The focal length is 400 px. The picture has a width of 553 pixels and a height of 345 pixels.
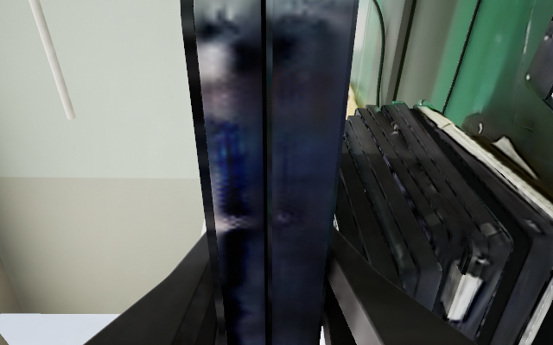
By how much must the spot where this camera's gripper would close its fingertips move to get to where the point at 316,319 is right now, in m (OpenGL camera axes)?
(0.012, -0.018, 0.017)

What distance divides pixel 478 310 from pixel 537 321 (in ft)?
0.14

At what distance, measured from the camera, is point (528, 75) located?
357 mm

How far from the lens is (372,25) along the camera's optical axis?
3.412 ft

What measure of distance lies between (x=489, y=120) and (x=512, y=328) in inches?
10.68

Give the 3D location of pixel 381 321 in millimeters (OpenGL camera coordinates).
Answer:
(17, -24, -65)

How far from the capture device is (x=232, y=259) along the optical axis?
0.09 metres

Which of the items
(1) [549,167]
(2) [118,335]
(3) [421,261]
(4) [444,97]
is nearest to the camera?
(2) [118,335]

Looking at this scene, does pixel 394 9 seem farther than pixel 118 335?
Yes

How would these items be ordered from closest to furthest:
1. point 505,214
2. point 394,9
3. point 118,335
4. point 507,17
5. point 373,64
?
point 118,335 → point 505,214 → point 507,17 → point 394,9 → point 373,64

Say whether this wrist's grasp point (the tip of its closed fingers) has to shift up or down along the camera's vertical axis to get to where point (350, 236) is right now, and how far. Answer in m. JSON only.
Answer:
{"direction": "down", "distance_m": 0.021}

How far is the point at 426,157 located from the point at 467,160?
34 mm

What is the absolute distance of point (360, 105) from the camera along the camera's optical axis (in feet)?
3.85

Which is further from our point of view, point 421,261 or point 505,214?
point 505,214

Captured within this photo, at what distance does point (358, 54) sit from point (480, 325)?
1042 millimetres

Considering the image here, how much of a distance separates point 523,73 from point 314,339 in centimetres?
42.3

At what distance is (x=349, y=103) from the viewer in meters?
1.21

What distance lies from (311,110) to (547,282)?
0.915 feet

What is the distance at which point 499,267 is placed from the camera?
0.26 m

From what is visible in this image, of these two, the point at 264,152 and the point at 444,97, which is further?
the point at 444,97

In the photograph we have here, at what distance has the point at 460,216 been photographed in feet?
0.90

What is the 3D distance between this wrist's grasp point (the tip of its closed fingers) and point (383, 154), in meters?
0.26

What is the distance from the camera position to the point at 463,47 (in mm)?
538

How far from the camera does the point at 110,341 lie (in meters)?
0.06

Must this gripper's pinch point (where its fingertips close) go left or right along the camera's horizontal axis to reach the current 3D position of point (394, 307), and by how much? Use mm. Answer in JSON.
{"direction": "right", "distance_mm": 22}

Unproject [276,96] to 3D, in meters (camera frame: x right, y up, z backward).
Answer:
(0.000, 0.013, -0.067)

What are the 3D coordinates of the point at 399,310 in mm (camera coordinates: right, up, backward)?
(21, -24, -69)
